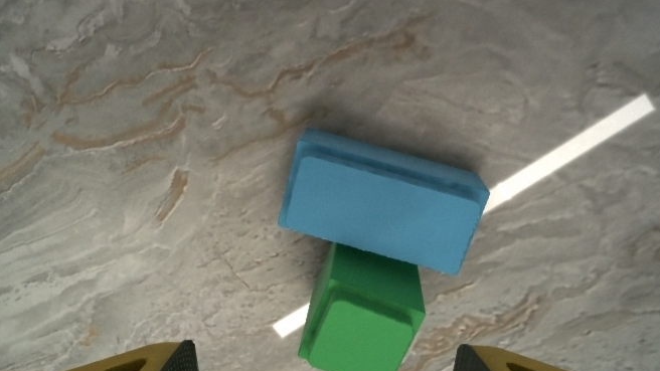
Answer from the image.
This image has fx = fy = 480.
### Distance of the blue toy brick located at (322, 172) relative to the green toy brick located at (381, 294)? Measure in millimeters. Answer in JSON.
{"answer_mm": 42}

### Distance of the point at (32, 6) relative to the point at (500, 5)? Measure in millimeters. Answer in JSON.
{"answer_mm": 159}

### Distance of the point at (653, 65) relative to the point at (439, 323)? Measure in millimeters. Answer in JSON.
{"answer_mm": 117}

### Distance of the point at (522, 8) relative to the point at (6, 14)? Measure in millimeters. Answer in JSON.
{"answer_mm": 176}

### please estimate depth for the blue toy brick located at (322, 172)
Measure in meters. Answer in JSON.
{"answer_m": 0.152}

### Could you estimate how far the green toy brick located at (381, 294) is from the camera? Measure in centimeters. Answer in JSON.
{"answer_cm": 15.0}

